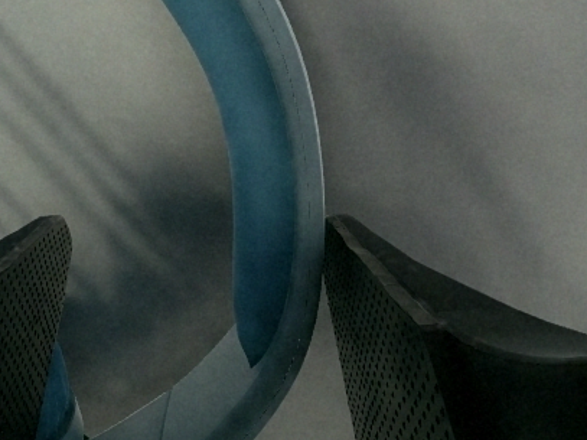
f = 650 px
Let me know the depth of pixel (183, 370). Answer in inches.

That's 7.9 inches.

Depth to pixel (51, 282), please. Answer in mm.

I'd say 133 millimetres.

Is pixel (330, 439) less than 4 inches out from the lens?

no

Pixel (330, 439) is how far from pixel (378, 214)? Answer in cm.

That's roughly 7.7 centimetres.

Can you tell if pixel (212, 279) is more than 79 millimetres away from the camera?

yes

